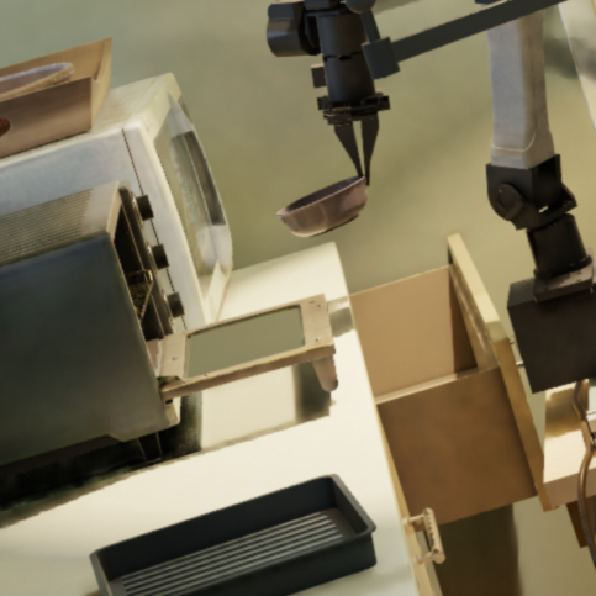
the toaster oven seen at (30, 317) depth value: 3.61 m
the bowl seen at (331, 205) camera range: 3.99 m
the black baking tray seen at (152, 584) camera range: 3.11 m
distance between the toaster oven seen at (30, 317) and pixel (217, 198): 0.90 m
